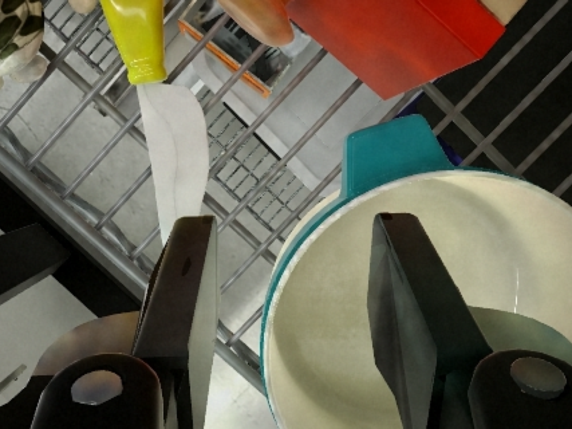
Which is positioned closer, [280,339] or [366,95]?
[280,339]

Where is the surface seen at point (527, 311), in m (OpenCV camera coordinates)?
(0.108, 0.043, 0.216)

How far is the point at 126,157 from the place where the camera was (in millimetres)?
917

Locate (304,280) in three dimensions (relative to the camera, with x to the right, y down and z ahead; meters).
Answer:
(0.008, 0.030, 0.212)

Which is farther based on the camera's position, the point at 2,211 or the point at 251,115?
the point at 2,211

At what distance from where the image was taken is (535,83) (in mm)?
562

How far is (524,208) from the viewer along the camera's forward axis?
180mm

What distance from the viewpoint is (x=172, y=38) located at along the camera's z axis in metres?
0.726

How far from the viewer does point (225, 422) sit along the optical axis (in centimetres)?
99.8

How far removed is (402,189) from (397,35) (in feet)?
0.287

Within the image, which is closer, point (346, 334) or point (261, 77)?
point (346, 334)

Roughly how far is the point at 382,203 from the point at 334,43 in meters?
0.071

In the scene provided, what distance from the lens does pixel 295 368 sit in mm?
214

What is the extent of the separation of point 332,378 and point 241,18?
15.8cm

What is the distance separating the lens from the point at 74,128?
2.965 ft

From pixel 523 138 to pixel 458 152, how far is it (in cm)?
7.8

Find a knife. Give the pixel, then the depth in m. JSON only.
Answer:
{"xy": [174, 122], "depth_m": 0.198}

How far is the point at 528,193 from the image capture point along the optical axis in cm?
16.0
